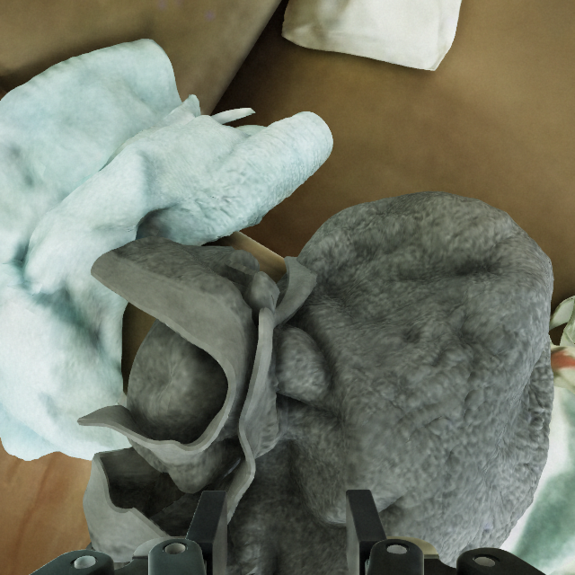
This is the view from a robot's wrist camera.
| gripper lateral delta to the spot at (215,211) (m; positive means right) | -0.033 |
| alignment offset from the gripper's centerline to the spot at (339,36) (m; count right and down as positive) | (+0.043, -0.264) |
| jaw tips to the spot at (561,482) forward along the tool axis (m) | 0.126 |
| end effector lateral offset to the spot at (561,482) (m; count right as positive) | +0.138 |
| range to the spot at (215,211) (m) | 0.291 |
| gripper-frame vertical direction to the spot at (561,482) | down |
